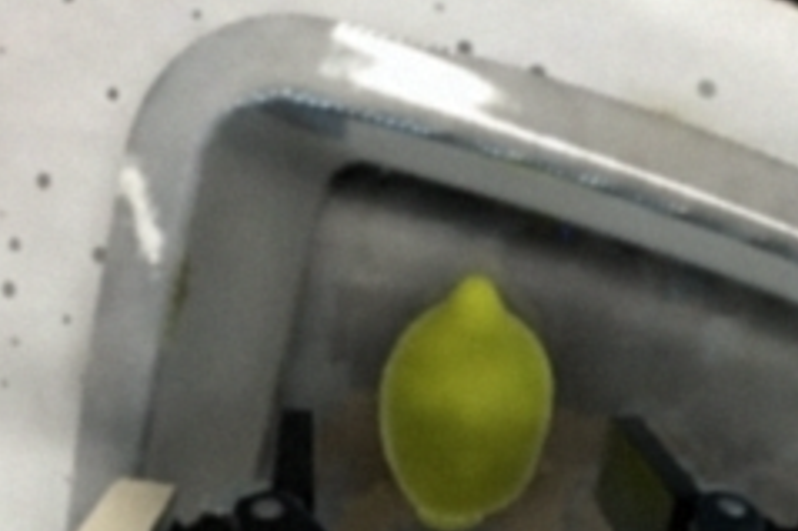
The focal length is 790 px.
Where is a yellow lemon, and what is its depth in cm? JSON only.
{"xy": [445, 415], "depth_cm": 16.0}
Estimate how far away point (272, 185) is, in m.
0.158
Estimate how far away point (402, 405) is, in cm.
16.7
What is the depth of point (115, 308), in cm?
13.8
